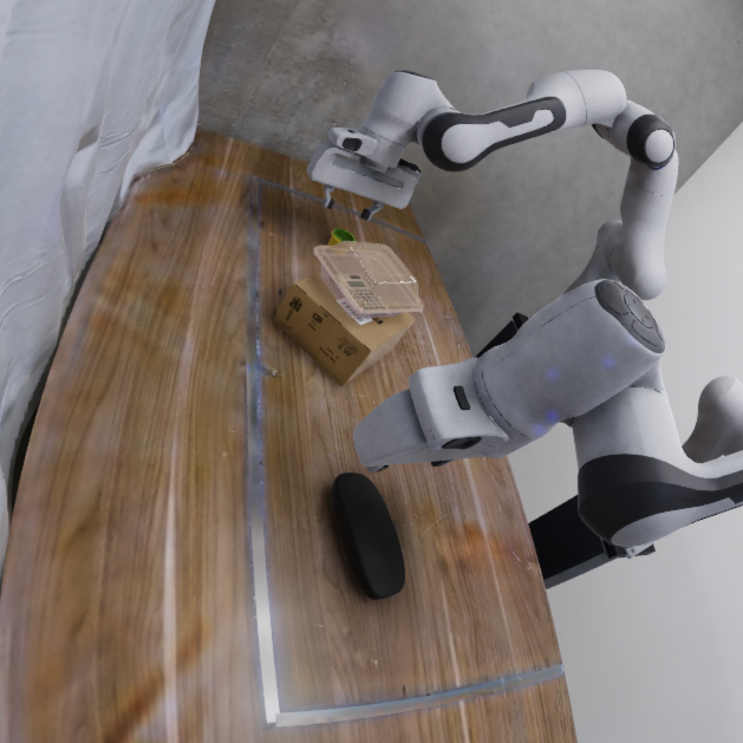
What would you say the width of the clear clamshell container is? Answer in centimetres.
Just about 12.3 centimeters.
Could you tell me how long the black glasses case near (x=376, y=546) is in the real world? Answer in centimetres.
It comes to about 16.0 centimeters.
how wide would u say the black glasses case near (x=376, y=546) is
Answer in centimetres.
6.8 centimeters wide.
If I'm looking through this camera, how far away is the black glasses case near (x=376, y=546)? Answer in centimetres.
Somewhere near 51.4 centimeters.
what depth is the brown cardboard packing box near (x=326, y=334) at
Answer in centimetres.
Looks like 64.3 centimeters.
